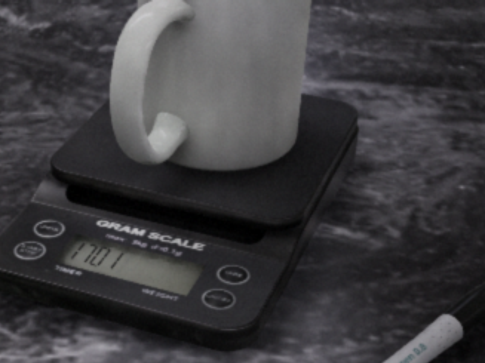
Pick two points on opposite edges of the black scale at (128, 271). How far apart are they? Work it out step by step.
Actual span: about 13.0 cm
Edges: (50, 163), (313, 235)
Apparent span = sqrt((313 - 50)^2 + (235 - 163)^2) = 273 px
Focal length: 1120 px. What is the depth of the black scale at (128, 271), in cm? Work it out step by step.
Depth = focal length * actual span / apparent span = 1120 * 13.0 / 273 = 53.3 cm
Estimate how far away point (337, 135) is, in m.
0.57
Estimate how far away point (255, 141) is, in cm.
52.7
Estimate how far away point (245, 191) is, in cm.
52.1
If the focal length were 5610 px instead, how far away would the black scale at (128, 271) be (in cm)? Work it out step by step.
Depth = focal length * actual span / apparent span = 5610 * 13.0 / 273 = 267.1 cm
